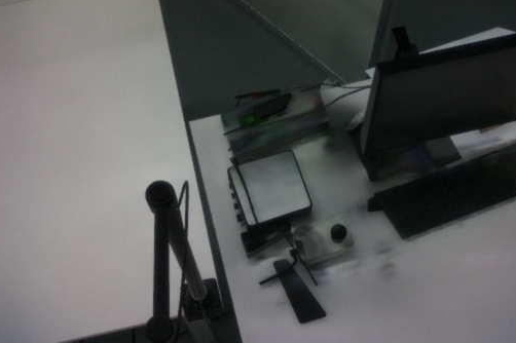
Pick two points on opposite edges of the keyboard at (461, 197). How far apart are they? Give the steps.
True size ≈ 11.2 cm
Endpoints: (451, 167), (468, 215)
Apparent size = √((468 - 451)² + (215 - 167)²) = 51 px
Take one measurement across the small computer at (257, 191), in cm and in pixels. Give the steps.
True size ≈ 15.8 cm
Endpoints: (232, 197), (304, 180)
Apparent size = √((304 - 232)² + (197 - 180)²) = 74 px
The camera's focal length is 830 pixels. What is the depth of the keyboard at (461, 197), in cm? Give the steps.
Distance = focal length · true size / apparent size = 830 · 11.2 / 51 = 182.3 cm
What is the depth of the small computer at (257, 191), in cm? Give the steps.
Distance = focal length · true size / apparent size = 830 · 15.8 / 74 = 177.2 cm
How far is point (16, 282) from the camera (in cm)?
170.6
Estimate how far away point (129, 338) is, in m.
2.417
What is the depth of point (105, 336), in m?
2.419
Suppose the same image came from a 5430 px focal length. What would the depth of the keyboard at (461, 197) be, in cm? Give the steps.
Distance = focal length · true size / apparent size = 5430 · 11.2 / 51 = 1192.5 cm
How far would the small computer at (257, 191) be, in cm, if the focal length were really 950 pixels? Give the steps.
Distance = focal length · true size / apparent size = 950 · 15.8 / 74 = 202.8 cm
